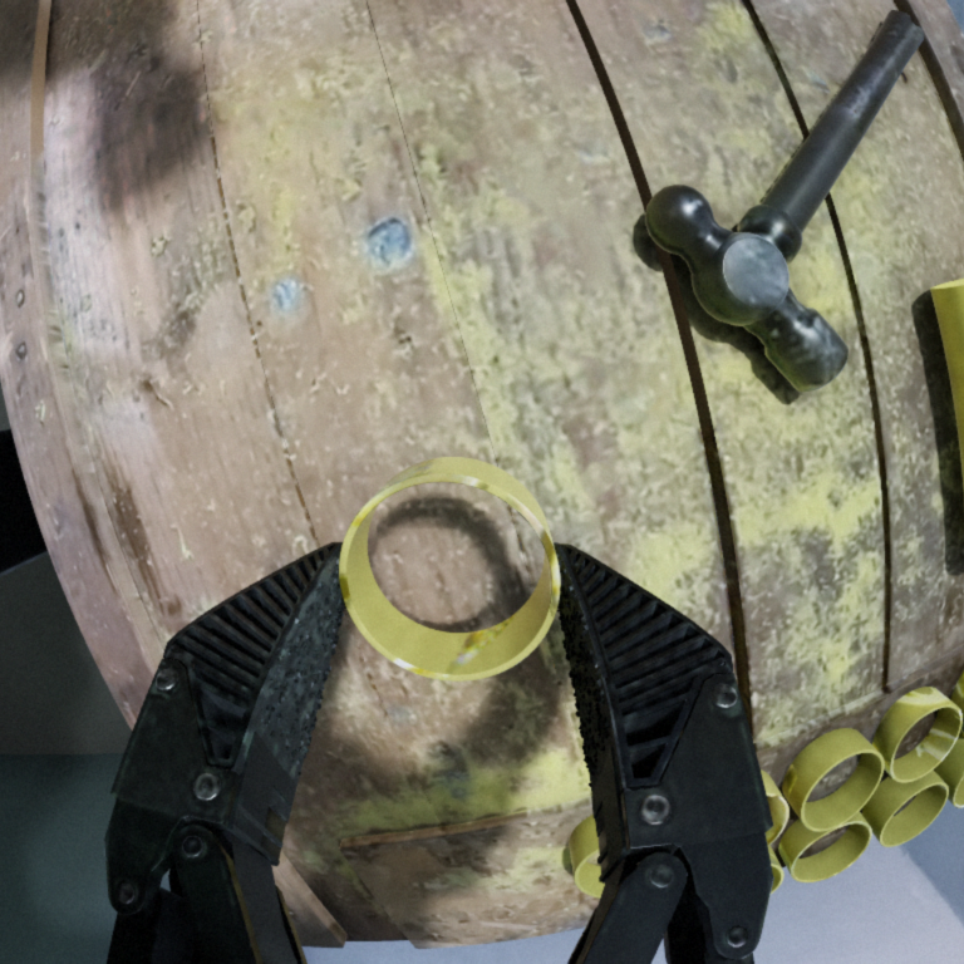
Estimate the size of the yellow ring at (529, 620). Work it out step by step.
Actual size ~ 5.1 cm
Opposite edges: (375, 493), (533, 651)
Size in the image = sqrt((533 - 375)**2 + (651 - 493)**2) = 223 px
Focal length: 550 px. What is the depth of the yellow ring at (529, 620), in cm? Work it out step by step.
Depth = focal length * actual size / size in the image = 550 * 5.1 / 223 = 12.6 cm
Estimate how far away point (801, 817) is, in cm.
20.2
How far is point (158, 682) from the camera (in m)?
0.09
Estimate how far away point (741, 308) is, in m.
0.16
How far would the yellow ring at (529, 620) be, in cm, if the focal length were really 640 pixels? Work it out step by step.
Depth = focal length * actual size / size in the image = 640 * 5.1 / 223 = 14.6 cm
